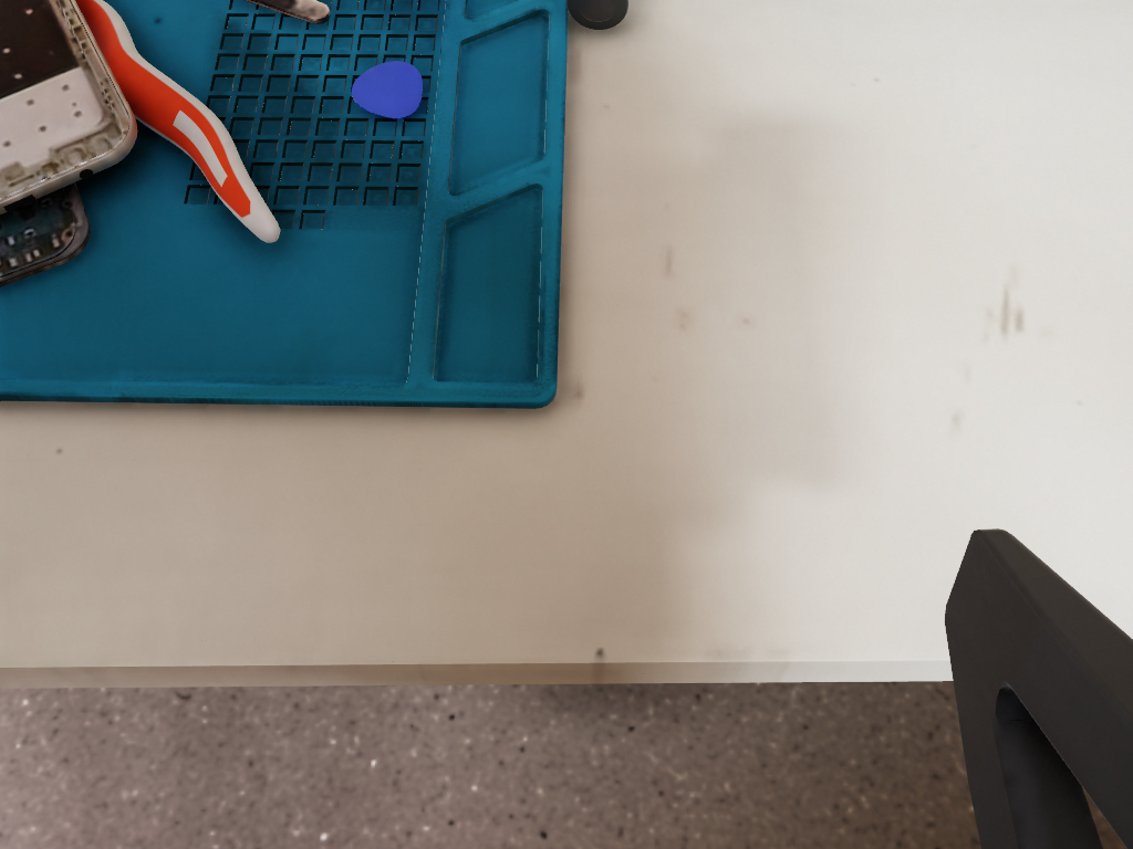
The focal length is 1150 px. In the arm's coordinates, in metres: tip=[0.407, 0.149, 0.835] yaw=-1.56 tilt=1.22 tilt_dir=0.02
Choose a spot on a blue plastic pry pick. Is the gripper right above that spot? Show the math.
Blue plastic pry pick: pixel (378, 92)
Spot straight below the gripper: below the picture
Gap right in the picture ≈ -0.044 m
Gap up in the picture ≈ 0.190 m
Picture right, in the arm's axes = (cos(yaw), sin(yaw)) = (cos(-1.56), sin(-1.56)) = (0.011, -1.000)
Picture up, in the arm's axes = (-sin(yaw), cos(yaw)) = (1.000, 0.011)
Move = gap right × picture right + gap up × picture up = -0.044 × (0.011, -1.000) + 0.190 × (1.000, 0.011) = (0.190, 0.046) m
New position = tip + move = (0.407, 0.149) + (0.190, 0.046) = (0.597, 0.195) m
Length of the move = √(0.190² + 0.046²) = 0.195 m
Lined up (within 0.02 m)? 0.195 ≥ 0.02, so no
